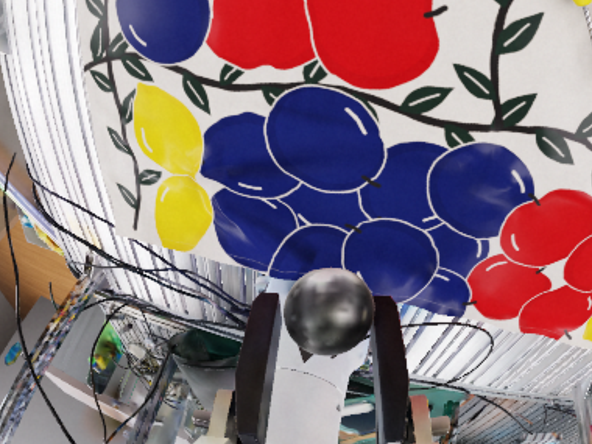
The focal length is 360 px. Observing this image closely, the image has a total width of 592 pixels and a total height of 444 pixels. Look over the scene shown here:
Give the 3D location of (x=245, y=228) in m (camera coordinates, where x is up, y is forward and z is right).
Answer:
(-0.007, 0.430, -0.062)

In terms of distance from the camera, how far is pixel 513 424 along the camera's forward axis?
0.746 metres

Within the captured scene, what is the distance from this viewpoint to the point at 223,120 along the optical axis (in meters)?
0.356

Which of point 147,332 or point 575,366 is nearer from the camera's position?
point 575,366

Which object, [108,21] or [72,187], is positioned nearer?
[108,21]

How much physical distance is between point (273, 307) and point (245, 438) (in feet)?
0.161

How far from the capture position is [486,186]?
1.039 ft

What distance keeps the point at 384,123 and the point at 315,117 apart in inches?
2.58

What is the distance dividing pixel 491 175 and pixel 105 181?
0.492m

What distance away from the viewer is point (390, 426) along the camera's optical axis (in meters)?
0.081

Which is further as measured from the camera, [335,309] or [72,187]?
[72,187]

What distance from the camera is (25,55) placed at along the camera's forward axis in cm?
36.0

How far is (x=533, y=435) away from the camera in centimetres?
76.4

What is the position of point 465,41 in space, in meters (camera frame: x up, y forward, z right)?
(0.151, 0.242, 0.133)

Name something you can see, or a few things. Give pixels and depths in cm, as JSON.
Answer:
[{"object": "dark grey ball", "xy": [343, 306], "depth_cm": 10.8}]

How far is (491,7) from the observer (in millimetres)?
217

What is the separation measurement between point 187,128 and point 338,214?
195 mm

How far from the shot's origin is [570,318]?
1.292 ft
